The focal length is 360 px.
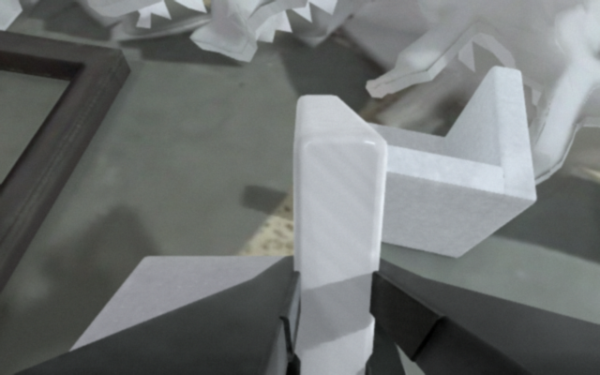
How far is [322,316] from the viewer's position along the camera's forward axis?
0.079 m

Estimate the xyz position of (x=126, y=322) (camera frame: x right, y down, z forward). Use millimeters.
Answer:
(-60, 47, 126)

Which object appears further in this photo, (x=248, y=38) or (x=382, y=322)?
(x=248, y=38)

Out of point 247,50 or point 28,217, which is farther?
point 247,50

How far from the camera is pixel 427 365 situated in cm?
4.9

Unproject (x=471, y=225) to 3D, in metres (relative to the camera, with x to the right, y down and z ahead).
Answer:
(0.128, 0.028, 0.272)

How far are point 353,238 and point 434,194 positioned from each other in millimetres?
190

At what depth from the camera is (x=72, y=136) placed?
345 millimetres

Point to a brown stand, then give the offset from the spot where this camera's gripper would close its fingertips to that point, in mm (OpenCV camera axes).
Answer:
[23,204], offset (-238, -10, 199)

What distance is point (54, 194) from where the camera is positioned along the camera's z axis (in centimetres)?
33.7

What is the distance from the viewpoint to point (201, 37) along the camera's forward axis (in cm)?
40.9

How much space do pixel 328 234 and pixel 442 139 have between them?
1.082 feet

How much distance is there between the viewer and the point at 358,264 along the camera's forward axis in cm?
7.5

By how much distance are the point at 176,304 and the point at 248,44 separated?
34.6cm

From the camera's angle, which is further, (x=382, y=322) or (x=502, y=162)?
(x=502, y=162)

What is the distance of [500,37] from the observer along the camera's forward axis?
1.123 ft

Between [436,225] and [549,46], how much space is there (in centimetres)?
18.5

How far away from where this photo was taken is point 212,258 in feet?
0.552
